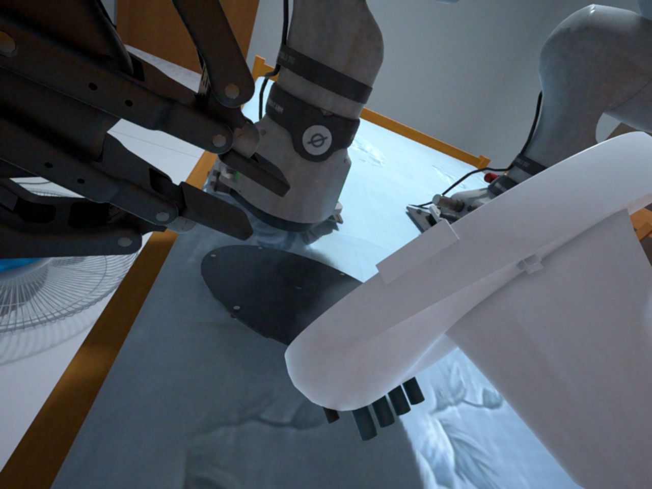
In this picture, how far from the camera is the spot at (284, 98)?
33.6 centimetres
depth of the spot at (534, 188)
9.7 centimetres
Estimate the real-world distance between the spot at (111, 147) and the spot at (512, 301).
16.8 centimetres
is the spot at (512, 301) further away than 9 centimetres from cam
yes
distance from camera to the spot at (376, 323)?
11.9 centimetres
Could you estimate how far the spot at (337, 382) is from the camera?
14.9 centimetres
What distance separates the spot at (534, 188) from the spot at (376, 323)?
7.2 centimetres
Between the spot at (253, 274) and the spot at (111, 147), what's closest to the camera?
the spot at (111, 147)
